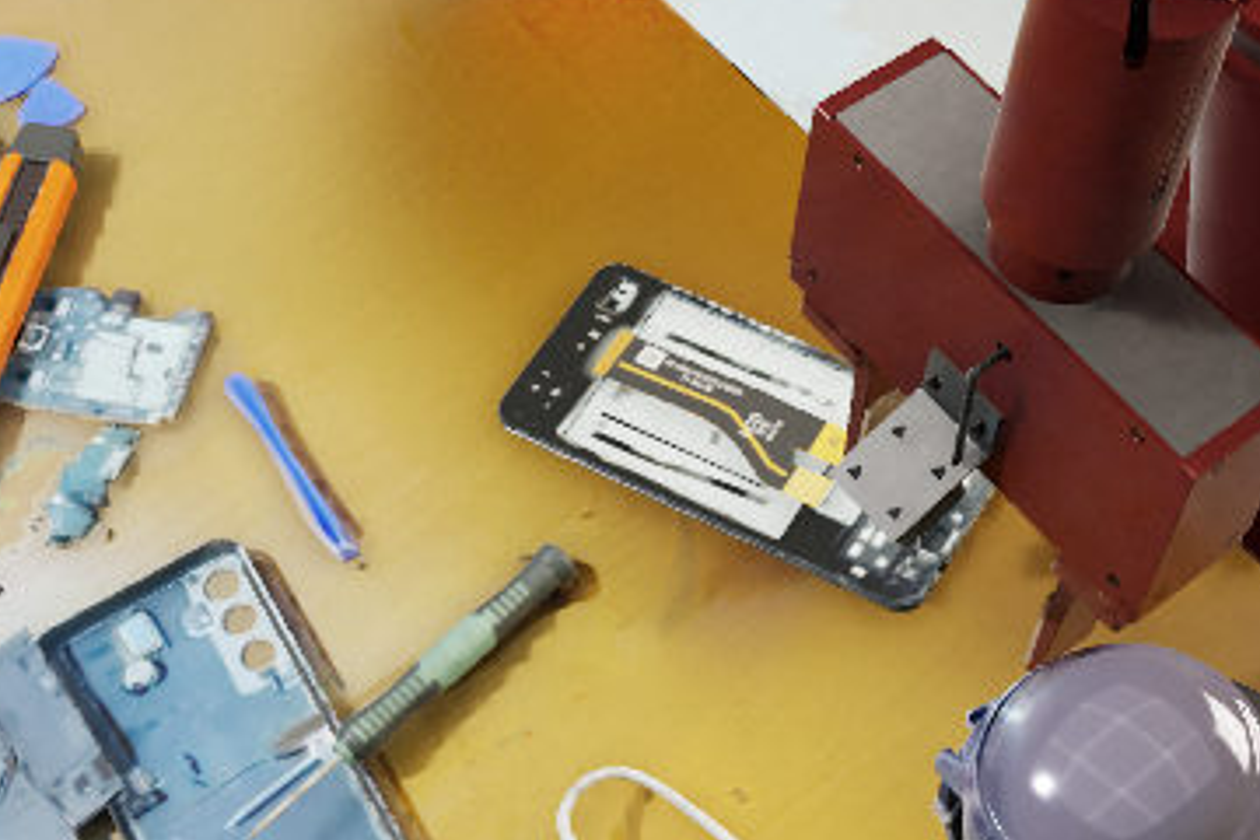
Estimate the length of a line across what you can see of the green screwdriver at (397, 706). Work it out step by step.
Actual size: about 13.2 cm
Endpoints: (251, 839), (566, 554)
Size in the image = sqrt((566 - 251)^2 + (839 - 554)^2) = 425 px
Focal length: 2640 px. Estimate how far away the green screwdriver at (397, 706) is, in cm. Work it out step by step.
Depth = focal length * actual size / size in the image = 2640 * 13.2 / 425 = 82.0 cm
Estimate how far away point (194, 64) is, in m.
0.993
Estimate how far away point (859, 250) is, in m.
0.701
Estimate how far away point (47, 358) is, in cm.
92.0
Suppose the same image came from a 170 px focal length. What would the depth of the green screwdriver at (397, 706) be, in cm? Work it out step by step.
Depth = focal length * actual size / size in the image = 170 * 13.2 / 425 = 5.3 cm
